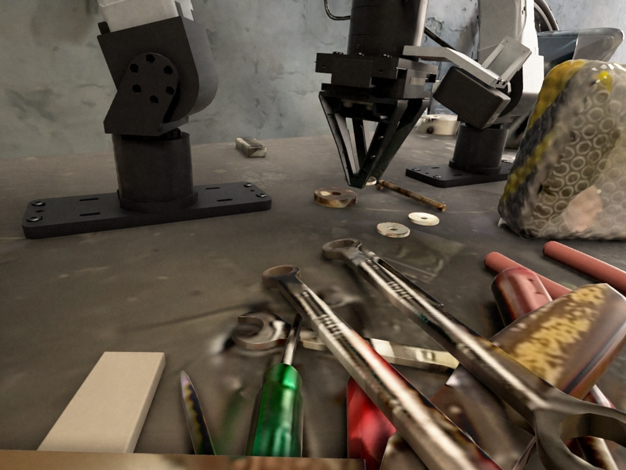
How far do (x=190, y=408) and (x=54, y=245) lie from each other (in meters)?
0.205

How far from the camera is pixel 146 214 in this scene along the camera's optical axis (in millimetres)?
319

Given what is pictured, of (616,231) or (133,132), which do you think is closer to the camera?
(133,132)

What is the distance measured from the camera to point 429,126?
888mm

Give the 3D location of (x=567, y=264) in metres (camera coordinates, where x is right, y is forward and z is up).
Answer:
(0.188, 0.287, -0.022)

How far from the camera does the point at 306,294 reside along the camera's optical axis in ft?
0.656

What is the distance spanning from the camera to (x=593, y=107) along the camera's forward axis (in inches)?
11.14

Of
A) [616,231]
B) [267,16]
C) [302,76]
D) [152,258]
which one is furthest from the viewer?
[302,76]

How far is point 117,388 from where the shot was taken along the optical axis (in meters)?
0.151

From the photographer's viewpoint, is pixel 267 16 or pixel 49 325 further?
pixel 267 16

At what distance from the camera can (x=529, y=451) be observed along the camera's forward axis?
10.8cm

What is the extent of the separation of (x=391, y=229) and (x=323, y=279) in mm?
114

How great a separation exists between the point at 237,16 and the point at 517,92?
0.433m

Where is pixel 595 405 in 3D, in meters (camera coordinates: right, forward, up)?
(0.073, 0.100, -0.044)

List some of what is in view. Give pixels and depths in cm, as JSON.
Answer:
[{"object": "pink handled pliers", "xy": [585, 262], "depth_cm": 27.6}, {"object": "green screwdriver", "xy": [271, 417], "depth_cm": 13.1}, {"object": "rusty metal rod", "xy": [424, 200], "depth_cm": 40.6}, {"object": "ring spanner", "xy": [419, 416], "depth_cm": 10.5}, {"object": "beige flat bar", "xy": [110, 427], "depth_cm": 13.6}]

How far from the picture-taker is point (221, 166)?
51.8cm

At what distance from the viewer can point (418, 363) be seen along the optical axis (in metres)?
0.181

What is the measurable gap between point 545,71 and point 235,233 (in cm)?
61.6
